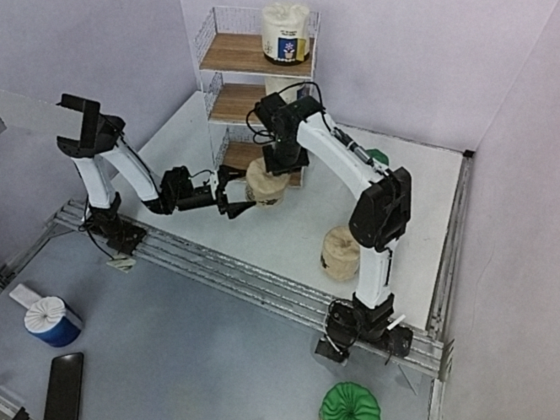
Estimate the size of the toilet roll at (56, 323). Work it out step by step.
Physical size: about 13.8 cm
Opposite edges: (31, 306), (77, 337)
Size in the image = sqrt((77 - 31)^2 + (337 - 306)^2) = 55 px
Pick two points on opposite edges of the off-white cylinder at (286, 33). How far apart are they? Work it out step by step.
Physical size: about 11.4 cm
Opposite edges: (262, 33), (308, 34)
Size in the image = sqrt((308 - 262)^2 + (34 - 33)^2) = 46 px
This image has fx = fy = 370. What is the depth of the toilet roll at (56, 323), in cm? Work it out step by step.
Distance from the camera = focal length * physical size / size in the image = 370 * 13.8 / 55 = 92.8 cm
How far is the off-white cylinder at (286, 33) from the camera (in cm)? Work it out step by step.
Distance from the camera = focal length * physical size / size in the image = 370 * 11.4 / 46 = 91.7 cm
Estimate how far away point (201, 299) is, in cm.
102.3
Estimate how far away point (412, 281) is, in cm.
102.7
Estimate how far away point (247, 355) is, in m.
0.926
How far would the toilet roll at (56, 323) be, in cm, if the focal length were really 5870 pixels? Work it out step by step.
Distance from the camera = focal length * physical size / size in the image = 5870 * 13.8 / 55 = 1472.8 cm
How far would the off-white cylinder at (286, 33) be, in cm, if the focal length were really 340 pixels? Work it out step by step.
Distance from the camera = focal length * physical size / size in the image = 340 * 11.4 / 46 = 84.3 cm
